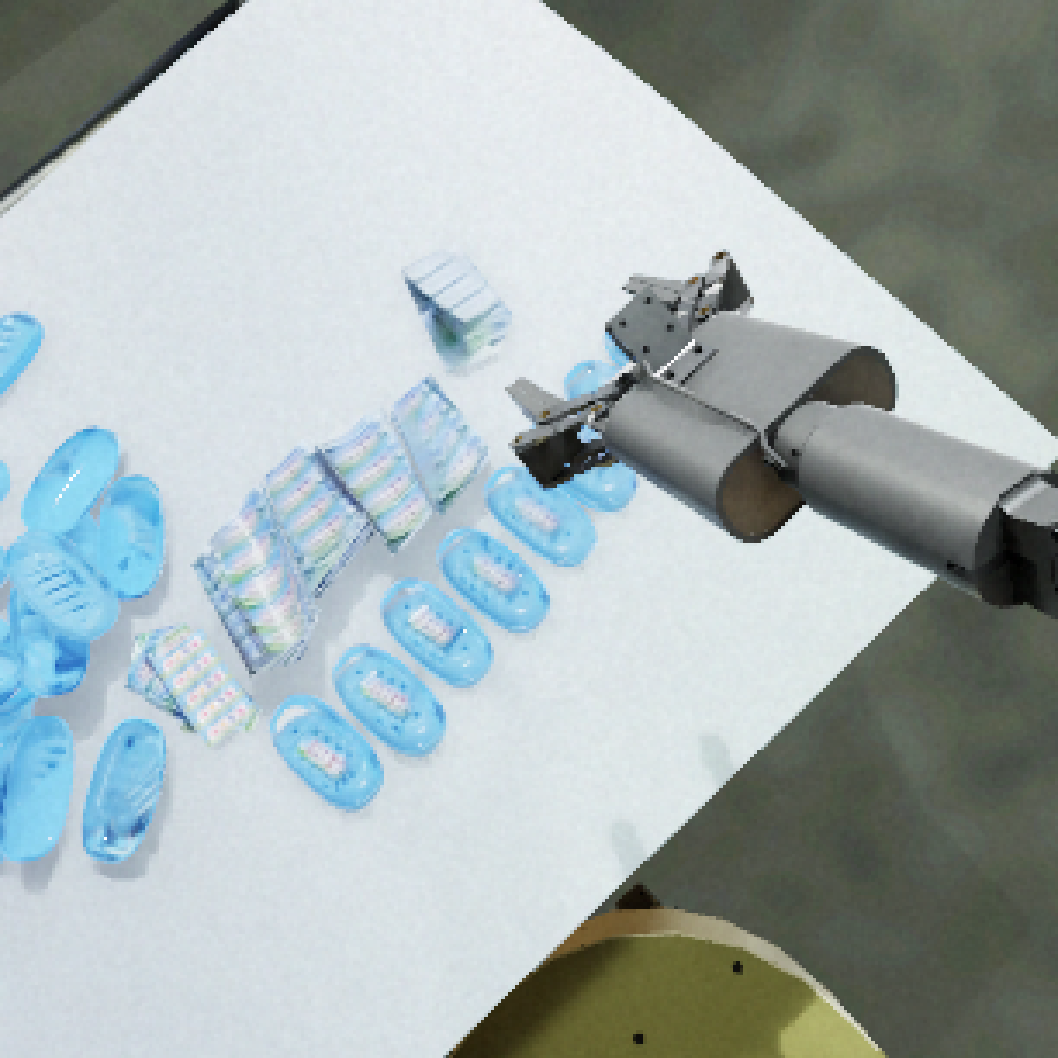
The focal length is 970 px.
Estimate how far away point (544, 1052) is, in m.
1.044
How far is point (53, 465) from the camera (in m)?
0.888
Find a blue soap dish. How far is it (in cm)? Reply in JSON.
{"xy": [126, 752], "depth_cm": 82.7}
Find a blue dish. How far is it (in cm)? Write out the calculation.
Location: (485, 558)
Opposite edges: (449, 535), (539, 625)
Span in pixels = √((539 - 449)² + (625 - 535)²) = 127 px
True span ≈ 10.9 cm
Distance = focal length · true span / span in pixels = 970 · 10.9 / 127 = 83.3 cm
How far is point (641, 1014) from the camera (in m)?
1.047
